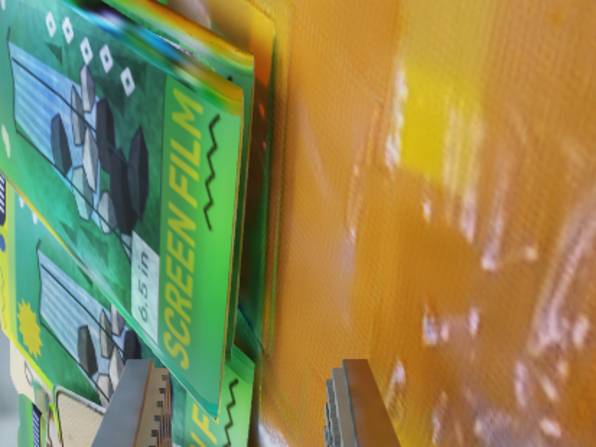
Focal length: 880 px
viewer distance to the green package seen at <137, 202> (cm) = 24.7
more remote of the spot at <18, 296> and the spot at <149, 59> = spot at <18, 296>
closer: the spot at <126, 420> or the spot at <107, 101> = spot at <126, 420>
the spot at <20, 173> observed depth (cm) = 32.8
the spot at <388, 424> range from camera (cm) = 14.3
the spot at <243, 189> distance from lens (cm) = 22.5
